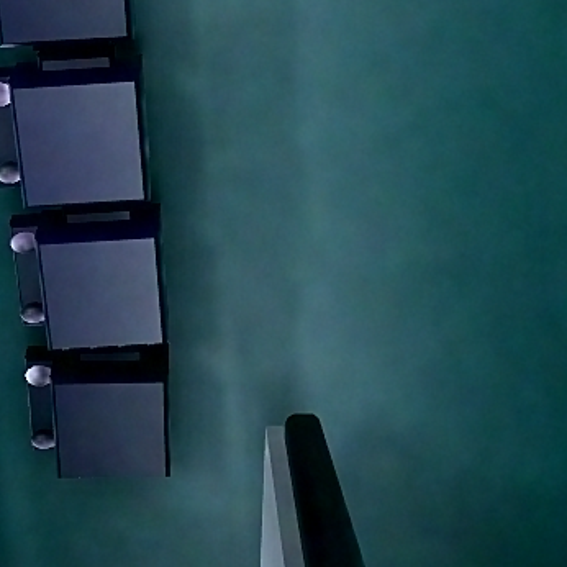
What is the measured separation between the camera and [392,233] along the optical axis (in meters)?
0.147

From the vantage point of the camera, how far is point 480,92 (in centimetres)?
14.0

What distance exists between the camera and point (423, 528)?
0.552 ft

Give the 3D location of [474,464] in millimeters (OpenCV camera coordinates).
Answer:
(27, 25, 164)

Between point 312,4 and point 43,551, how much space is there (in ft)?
0.286

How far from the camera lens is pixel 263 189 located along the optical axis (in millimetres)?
143

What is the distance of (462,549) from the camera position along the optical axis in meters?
0.170

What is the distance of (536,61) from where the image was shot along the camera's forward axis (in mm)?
139

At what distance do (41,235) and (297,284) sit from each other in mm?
35

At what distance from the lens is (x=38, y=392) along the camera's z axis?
5.82 inches

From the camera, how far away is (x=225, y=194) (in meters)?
0.143

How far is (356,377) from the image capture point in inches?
6.15

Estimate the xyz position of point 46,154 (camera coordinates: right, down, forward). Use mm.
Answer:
(-27, -15, 127)

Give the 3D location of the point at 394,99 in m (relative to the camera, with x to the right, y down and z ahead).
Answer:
(0.013, -0.022, 0.140)
